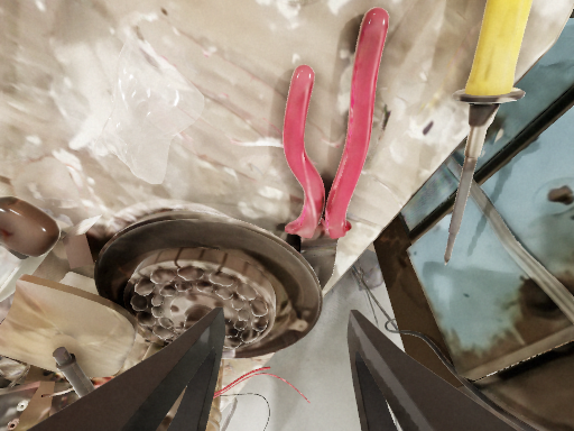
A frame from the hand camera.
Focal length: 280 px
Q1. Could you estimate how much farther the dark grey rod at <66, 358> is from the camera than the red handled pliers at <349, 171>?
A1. 37mm

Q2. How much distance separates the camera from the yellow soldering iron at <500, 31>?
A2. 133mm

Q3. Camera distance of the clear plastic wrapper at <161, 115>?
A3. 162mm

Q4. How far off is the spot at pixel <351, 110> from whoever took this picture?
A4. 166mm

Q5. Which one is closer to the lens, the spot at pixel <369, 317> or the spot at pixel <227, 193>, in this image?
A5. the spot at pixel <227, 193>

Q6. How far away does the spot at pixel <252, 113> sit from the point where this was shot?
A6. 180mm

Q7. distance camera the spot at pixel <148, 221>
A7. 196mm

